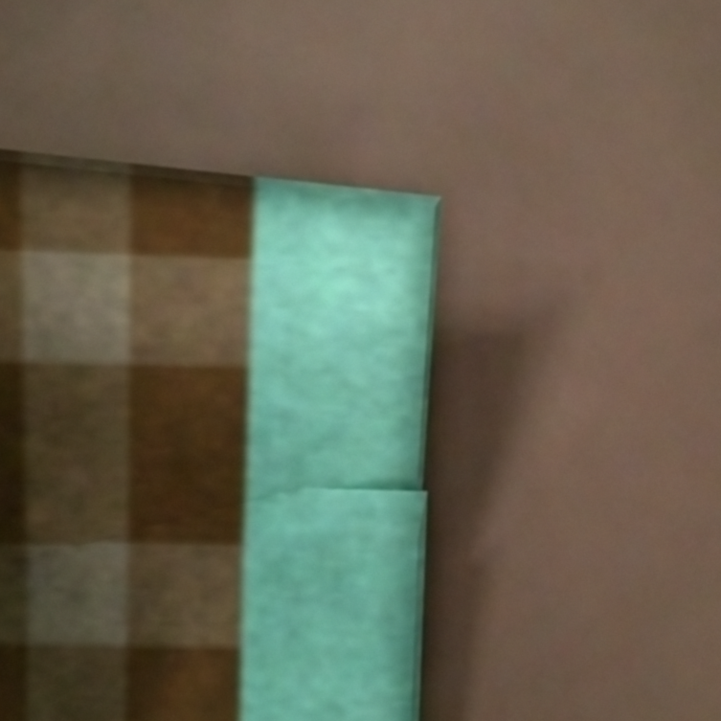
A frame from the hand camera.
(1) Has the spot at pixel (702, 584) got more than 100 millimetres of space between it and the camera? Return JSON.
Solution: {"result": true}
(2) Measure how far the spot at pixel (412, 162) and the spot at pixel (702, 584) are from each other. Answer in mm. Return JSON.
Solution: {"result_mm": 79}
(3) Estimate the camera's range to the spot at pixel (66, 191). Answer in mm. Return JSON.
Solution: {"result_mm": 187}
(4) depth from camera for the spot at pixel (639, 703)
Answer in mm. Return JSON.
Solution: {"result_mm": 213}
